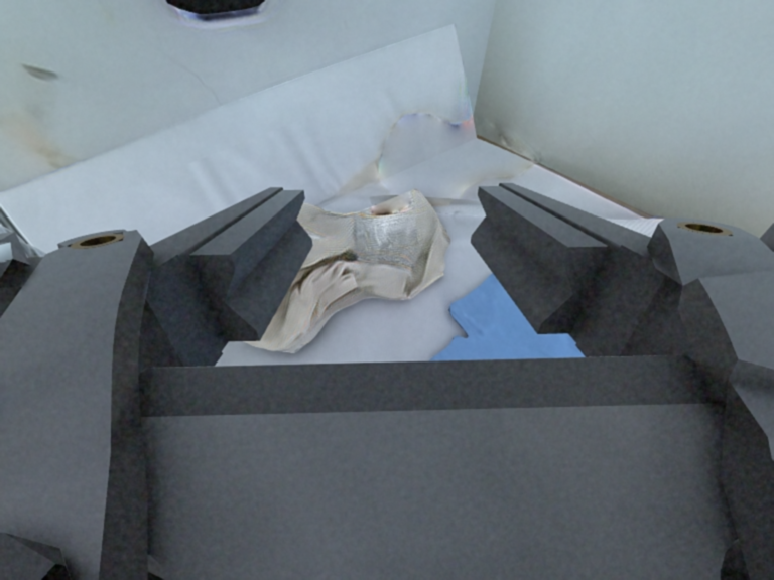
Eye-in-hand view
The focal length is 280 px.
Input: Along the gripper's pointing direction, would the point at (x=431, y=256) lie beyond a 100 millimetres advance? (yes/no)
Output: yes
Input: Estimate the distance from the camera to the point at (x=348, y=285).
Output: 335 millimetres
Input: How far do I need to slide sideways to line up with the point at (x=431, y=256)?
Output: 65 millimetres to the right
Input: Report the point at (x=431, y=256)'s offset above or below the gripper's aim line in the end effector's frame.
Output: 130 millimetres down
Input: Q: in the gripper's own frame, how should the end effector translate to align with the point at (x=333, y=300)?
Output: 65 millimetres to the left and 157 millimetres down
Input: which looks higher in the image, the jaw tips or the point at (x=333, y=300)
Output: the jaw tips
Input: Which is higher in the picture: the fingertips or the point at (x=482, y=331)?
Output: the fingertips
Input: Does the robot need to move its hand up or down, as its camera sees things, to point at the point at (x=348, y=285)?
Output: down
